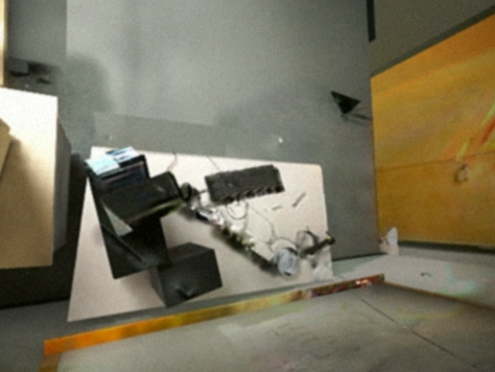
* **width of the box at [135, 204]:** 0.13 m
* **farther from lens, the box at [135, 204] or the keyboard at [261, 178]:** The keyboard
